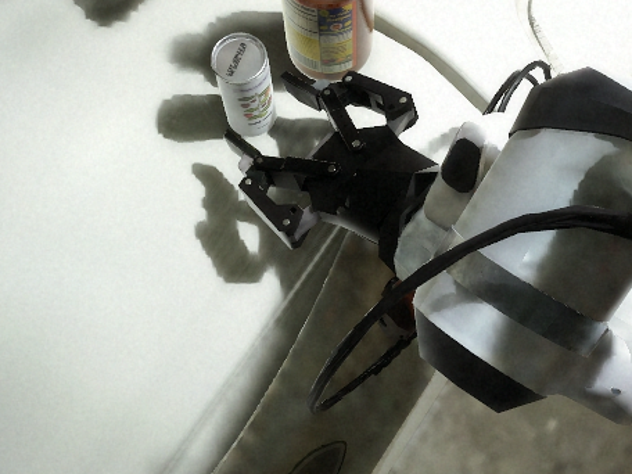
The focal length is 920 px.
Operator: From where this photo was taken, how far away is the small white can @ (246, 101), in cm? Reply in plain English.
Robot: The image puts the small white can @ (246, 101) at a depth of 69.1 centimeters.
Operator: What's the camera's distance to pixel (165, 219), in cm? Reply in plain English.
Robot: The image puts pixel (165, 219) at a depth of 72.6 centimeters.
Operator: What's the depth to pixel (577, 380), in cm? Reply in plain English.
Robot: Pixel (577, 380) appears at a camera distance of 47.9 centimeters.
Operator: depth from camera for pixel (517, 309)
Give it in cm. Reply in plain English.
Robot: The estimated depth of pixel (517, 309) from the camera is 44.8 centimeters.
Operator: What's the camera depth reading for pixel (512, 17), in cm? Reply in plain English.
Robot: Pixel (512, 17) sits 78.8 centimeters from the camera.
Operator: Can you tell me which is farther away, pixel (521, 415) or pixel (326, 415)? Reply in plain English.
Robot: From the camera's viewpoint, the farther of pixel (521, 415) and pixel (326, 415) is pixel (521, 415).
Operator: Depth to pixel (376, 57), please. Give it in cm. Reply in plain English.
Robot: The image puts pixel (376, 57) at a depth of 76.3 centimeters.
